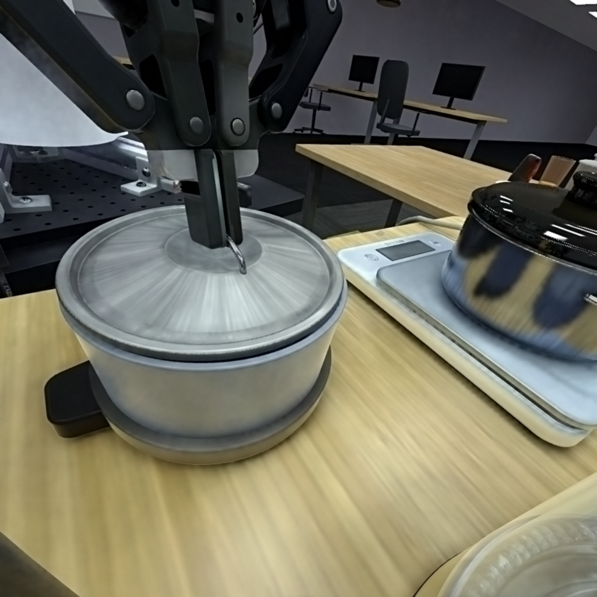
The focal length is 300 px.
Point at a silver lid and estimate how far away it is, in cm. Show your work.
Location: (119, 285)
Endpoints: (55, 277), (342, 289)
Size in pixels = sqrt((342 - 55)**2 + (289 - 277)**2) = 287 px
Real size ~ 11.2 cm
Distance = focal length * real size / size in pixels = 300 * 11.2 / 287 = 11.7 cm
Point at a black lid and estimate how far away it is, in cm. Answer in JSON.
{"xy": [565, 238], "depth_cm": 14.7}
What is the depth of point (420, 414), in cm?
16.7
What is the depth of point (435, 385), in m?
0.185
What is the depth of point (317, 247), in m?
0.167
